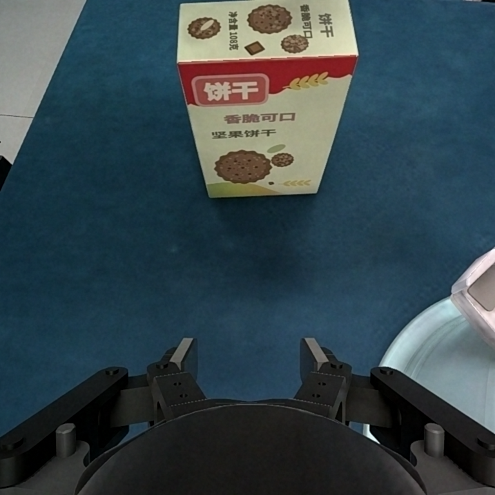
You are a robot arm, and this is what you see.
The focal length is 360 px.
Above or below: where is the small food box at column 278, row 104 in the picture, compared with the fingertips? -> In the picture, the small food box at column 278, row 104 is above the fingertips.
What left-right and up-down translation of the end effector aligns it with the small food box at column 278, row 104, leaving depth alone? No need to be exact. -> Right: 1 inch; up: 6 inches.
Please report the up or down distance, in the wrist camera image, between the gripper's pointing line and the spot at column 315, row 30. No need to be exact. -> Up: 7 inches.
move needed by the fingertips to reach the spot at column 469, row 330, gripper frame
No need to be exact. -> Right: 5 inches; up: 0 inches; forward: 1 inch.
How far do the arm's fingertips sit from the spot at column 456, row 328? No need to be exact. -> About 6 inches.
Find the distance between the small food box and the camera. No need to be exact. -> About 9 inches.
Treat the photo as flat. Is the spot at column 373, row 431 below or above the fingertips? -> The spot at column 373, row 431 appears below the fingertips in the photo.
